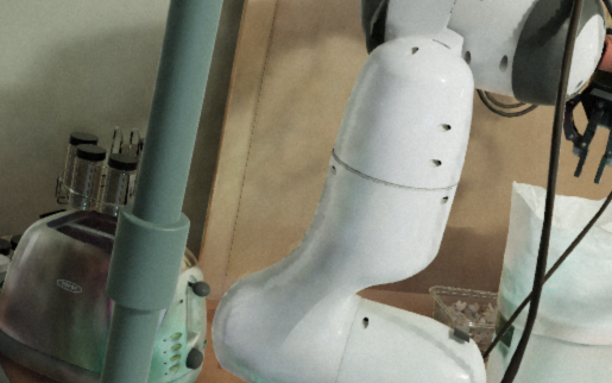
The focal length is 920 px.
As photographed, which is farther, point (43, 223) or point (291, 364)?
point (43, 223)

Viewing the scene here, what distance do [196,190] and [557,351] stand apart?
2.086 ft

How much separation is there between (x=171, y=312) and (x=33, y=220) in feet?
1.56

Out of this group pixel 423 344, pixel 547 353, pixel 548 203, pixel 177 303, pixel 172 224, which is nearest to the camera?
pixel 172 224

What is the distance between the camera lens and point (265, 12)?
55.24 inches

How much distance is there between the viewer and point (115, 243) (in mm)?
556

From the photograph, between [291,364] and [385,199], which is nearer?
[385,199]

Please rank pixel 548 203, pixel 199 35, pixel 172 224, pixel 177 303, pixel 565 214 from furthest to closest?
1. pixel 565 214
2. pixel 177 303
3. pixel 548 203
4. pixel 172 224
5. pixel 199 35

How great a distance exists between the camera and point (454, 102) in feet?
2.42

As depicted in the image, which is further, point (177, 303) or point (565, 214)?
point (565, 214)

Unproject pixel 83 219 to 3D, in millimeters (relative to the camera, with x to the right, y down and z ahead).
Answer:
(-296, 37, 1218)

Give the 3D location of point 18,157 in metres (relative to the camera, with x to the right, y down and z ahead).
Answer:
(-0.455, -0.053, 1.438)

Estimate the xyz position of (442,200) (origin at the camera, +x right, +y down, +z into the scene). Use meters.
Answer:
(0.114, 0.007, 0.781)

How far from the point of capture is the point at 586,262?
1204 mm

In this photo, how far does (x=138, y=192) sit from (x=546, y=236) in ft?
1.10

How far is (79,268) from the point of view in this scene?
3.667ft

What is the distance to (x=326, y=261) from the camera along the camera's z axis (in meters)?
0.79

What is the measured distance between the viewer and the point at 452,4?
772mm

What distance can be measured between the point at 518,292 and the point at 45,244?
24.47 inches

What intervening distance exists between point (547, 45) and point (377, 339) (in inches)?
11.38

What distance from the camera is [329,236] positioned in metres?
0.79

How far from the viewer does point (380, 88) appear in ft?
2.42

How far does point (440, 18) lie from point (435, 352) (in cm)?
28.9
